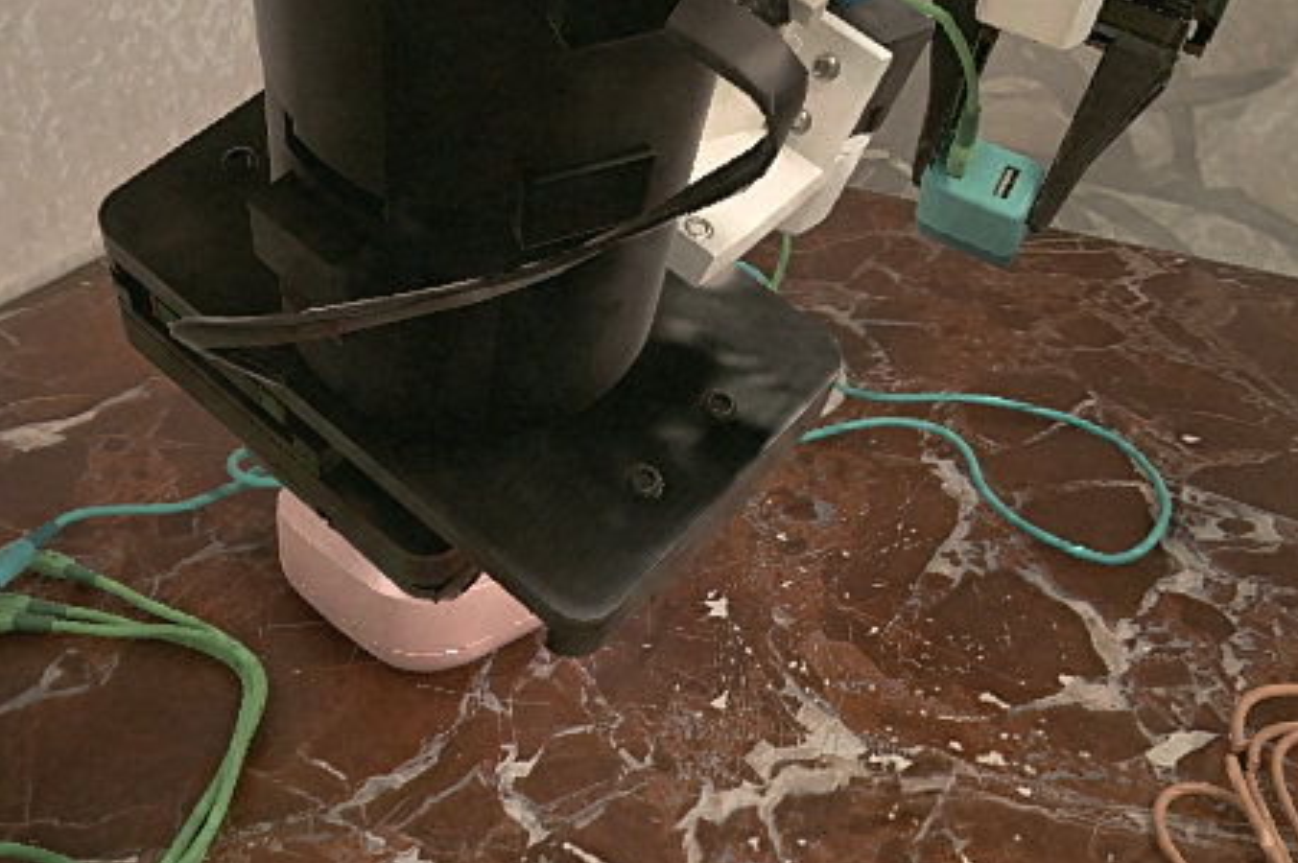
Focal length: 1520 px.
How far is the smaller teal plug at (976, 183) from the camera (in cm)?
54.5
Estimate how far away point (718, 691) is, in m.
0.50
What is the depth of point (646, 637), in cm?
52.2
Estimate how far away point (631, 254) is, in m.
0.20
